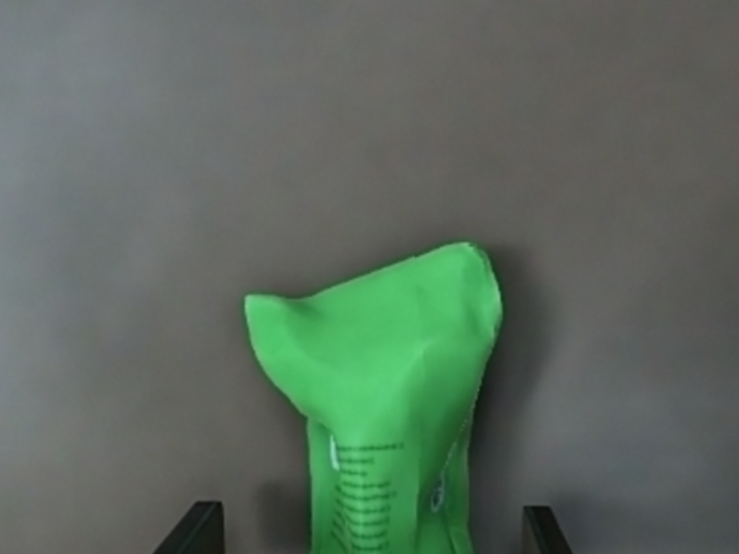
Which has the larger depth value, the point at 273,448 or the point at 402,521?
The point at 273,448
What distance separates the point at 440,86 from the camera?
Approximately 147 millimetres
Tell me the distance between the camera and the point at 618,385.
Approximately 148 millimetres
Say the depth of the point at 606,475.
Approximately 150 millimetres
